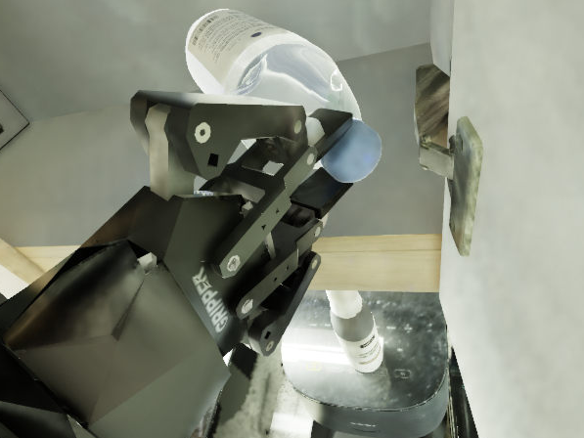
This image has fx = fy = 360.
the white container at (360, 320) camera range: 411 mm.
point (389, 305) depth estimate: 578 mm.
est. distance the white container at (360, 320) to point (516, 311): 312 mm.
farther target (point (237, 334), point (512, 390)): Point (237, 334).
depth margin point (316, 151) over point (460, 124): 24 mm.
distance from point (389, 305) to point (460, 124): 490 mm.
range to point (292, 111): 131 mm.
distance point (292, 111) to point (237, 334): 97 mm.
